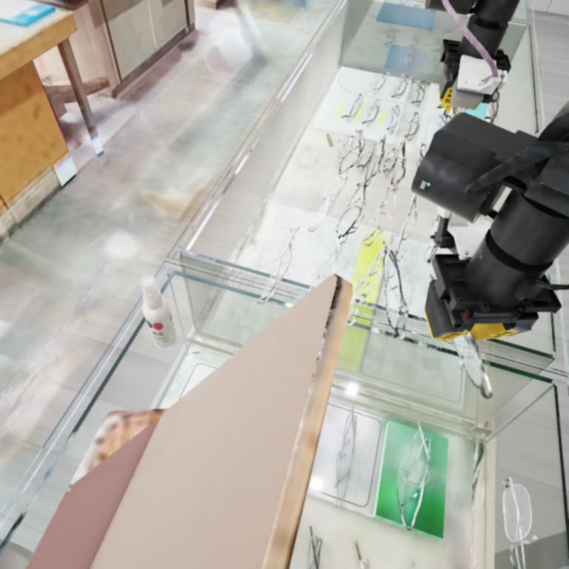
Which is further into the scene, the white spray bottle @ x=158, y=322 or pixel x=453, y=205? the white spray bottle @ x=158, y=322
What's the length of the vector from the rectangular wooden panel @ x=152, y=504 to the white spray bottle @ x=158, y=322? 8.0 inches
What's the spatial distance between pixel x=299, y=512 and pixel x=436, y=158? 11.1 inches
